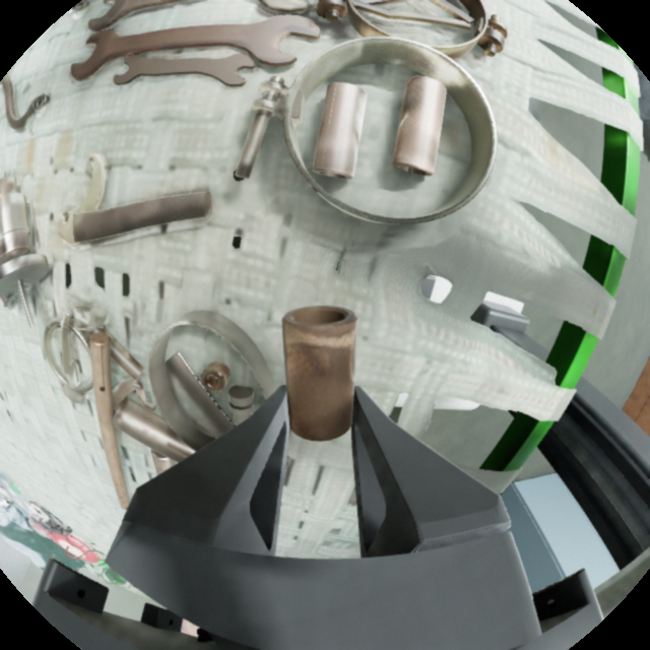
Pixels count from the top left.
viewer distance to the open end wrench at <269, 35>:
0.12 m
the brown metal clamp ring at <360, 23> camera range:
0.11 m
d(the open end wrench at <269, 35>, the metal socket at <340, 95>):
0.09 m
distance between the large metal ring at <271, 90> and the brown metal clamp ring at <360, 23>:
0.09 m
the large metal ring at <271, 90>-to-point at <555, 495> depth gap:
0.89 m
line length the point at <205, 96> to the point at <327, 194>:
0.13 m
